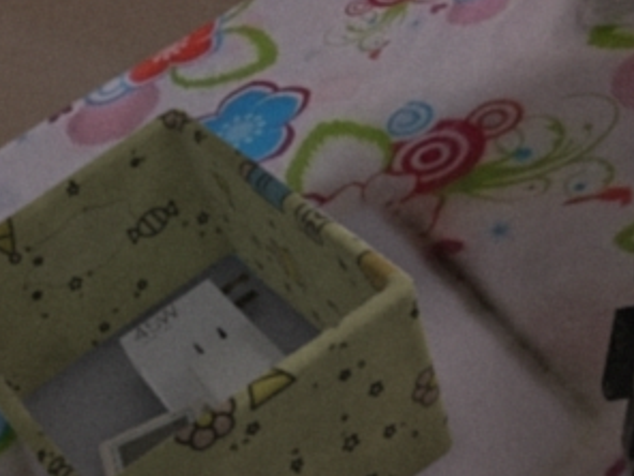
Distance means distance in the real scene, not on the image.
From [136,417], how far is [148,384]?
0.75 inches

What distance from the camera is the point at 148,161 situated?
0.691m

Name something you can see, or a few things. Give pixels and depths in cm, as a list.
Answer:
- cartoon fabric storage box (228,470): 53.9 cm

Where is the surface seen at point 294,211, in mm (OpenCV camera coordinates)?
(-10, -12, 603)

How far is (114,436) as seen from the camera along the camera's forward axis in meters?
0.671

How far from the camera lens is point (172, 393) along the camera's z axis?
65.3cm

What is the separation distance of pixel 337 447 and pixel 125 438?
0.401 feet

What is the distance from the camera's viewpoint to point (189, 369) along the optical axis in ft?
2.060

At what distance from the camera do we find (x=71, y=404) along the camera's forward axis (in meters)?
0.698

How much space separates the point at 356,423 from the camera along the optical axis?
0.565 metres

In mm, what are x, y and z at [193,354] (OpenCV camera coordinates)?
(-58, 55, 654)

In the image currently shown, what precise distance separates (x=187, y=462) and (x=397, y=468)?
4.25 inches

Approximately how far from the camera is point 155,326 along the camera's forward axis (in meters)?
0.676

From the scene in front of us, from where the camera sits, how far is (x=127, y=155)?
2.238ft
